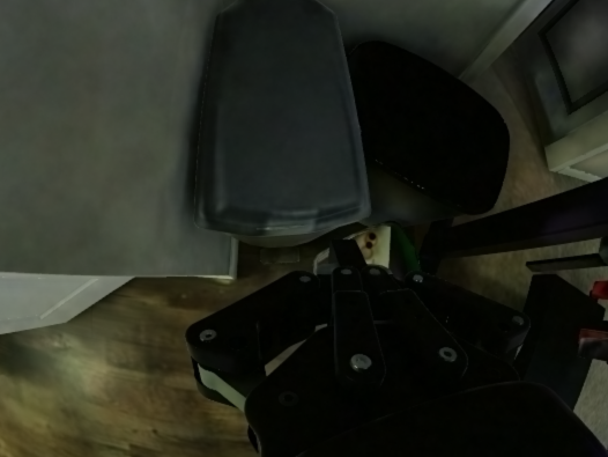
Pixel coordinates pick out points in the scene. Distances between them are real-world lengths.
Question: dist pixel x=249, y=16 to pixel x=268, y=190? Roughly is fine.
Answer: Roughly 32 cm

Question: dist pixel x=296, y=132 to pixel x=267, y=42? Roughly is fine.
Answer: Roughly 18 cm

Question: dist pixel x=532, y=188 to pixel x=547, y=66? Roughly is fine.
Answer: Roughly 69 cm

